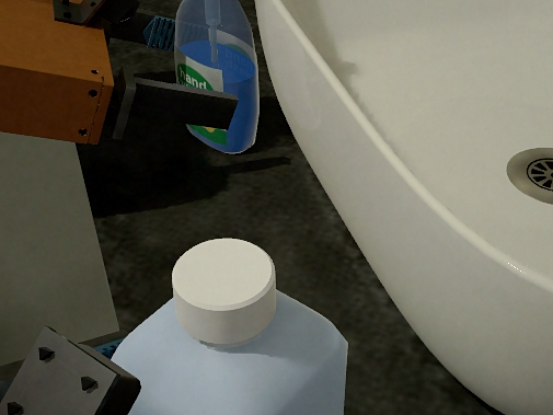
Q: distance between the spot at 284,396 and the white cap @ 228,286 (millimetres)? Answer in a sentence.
I'd say 42 mm.
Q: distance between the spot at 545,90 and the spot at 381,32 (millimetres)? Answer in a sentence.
I'd say 135 mm.
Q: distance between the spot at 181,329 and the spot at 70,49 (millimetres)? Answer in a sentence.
I'd say 268 mm.
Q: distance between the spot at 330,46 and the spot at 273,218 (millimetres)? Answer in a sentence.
I'd say 169 mm.
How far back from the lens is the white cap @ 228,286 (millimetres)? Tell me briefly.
About 266 mm.
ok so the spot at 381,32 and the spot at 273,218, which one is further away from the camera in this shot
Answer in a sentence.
It's the spot at 381,32.
